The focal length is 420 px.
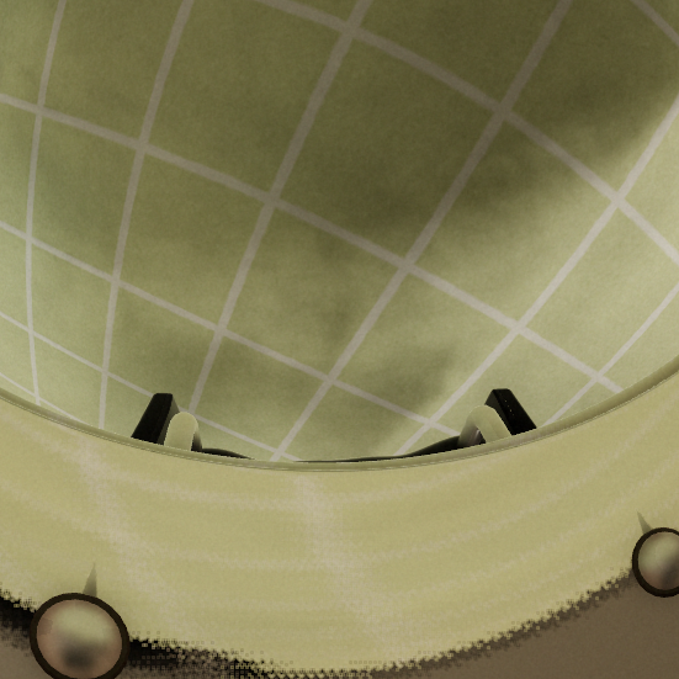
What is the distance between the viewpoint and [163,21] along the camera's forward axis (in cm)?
7.5

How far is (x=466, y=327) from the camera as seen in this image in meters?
0.120

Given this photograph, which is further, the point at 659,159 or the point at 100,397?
the point at 100,397

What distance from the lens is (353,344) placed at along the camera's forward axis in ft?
0.420

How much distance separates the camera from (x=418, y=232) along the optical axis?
0.104 meters

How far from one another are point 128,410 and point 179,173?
0.110 m

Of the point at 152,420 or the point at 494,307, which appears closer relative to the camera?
the point at 152,420

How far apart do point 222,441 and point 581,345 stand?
0.456 ft

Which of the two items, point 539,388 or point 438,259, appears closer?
point 438,259

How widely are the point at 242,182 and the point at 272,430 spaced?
9.4 cm

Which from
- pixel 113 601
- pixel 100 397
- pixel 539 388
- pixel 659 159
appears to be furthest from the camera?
pixel 100 397

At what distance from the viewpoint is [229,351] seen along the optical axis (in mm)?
135

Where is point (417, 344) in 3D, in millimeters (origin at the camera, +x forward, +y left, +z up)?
(125, -23, -2)

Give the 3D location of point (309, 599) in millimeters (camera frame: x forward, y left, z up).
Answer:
(36, 2, -25)

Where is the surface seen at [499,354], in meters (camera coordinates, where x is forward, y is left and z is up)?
(0.124, -0.050, -0.005)

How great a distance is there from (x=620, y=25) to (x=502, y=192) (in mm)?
55

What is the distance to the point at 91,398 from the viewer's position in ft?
0.534

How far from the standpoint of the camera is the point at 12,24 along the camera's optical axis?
0.071m

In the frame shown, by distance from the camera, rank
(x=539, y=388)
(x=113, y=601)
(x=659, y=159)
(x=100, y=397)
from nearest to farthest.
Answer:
(x=113, y=601), (x=659, y=159), (x=539, y=388), (x=100, y=397)

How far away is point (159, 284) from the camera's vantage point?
0.401 ft

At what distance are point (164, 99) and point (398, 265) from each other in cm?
7.6

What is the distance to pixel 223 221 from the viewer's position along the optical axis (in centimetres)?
10.8

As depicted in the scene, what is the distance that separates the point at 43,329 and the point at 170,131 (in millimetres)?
104
